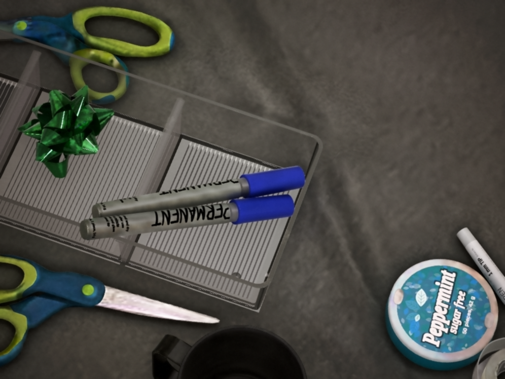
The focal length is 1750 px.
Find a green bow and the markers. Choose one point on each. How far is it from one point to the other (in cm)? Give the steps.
Green bow: pixel (64, 131), depth ≈ 128.2 cm
Markers: pixel (152, 219), depth ≈ 120.9 cm
Gap in the image plane ≈ 9.3 cm
Depth gap = 128.2 - 120.9 = 7.3 cm
Distance = √(gap in the image plane² + depth gap²) = √(9.3² + 7.3²) = 11.8 cm
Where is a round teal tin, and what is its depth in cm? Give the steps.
Position in the image: (431, 322)
Edge pixels: (389, 295), (494, 333)
Apparent size = √((494 - 389)² + (333 - 295)²) = 112 px
Physical size ≈ 7.8 cm
Depth = focal length × physical size / apparent size = 1750 × 7.8 / 112 = 121.9 cm
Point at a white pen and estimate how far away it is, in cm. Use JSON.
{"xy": [483, 265], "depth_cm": 125.9}
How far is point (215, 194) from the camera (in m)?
1.242
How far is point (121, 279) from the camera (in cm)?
125.2
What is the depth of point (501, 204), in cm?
129.2
